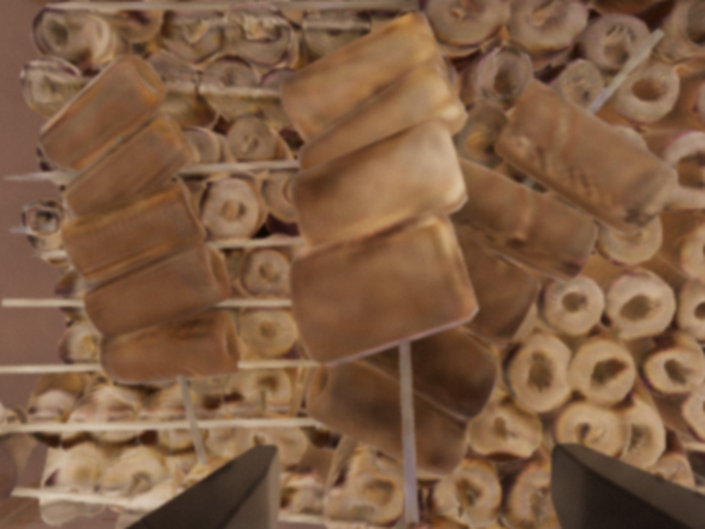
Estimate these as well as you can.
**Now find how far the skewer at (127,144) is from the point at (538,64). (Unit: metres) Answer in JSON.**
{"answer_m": 0.120}

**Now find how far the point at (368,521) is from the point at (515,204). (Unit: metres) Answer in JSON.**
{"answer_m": 0.102}

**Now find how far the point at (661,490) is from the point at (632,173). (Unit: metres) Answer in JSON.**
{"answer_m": 0.081}

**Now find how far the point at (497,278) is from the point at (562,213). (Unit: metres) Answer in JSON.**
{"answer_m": 0.022}

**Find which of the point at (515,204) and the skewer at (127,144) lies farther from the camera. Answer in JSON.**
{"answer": "skewer at (127,144)"}

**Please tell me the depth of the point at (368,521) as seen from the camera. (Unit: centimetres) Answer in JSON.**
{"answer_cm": 18.1}

